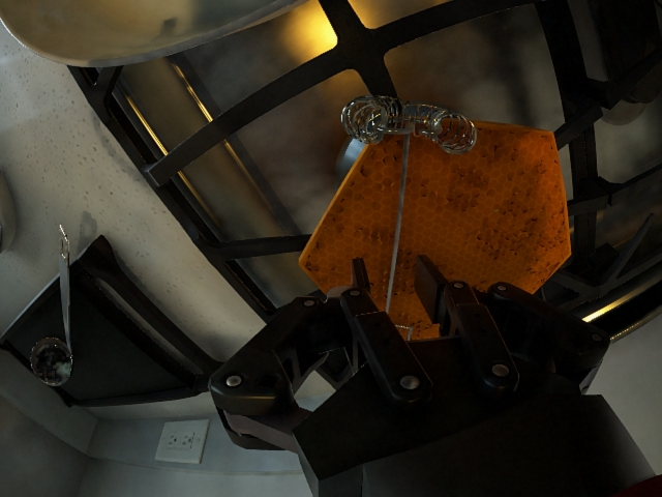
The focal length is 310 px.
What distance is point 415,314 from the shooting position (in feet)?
0.70

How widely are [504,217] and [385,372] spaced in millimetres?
139

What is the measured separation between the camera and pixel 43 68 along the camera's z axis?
0.474ft

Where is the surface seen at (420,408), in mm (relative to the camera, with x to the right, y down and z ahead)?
(22, 39, 68)

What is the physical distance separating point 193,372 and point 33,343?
30.9 centimetres

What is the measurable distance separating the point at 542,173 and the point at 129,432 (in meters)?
0.76

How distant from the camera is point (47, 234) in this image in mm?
236

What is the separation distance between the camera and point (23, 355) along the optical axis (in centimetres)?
36.8

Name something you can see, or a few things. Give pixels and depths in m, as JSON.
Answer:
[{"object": "steel utensil", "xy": [51, 354], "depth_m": 0.303}, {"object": "black tray", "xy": [104, 333], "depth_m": 0.291}, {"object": "coiled wire utensil", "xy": [375, 138], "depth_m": 0.111}]

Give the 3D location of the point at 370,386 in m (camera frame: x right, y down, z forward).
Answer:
(0.011, 0.038, 0.081)

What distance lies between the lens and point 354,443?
6.2 cm

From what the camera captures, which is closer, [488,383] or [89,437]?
[488,383]

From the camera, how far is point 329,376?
0.27 m

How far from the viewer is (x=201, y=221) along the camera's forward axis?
7.95 inches

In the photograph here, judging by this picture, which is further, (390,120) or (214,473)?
(214,473)

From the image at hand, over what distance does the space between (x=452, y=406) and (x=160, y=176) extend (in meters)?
0.18

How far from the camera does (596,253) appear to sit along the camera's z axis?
0.22 metres
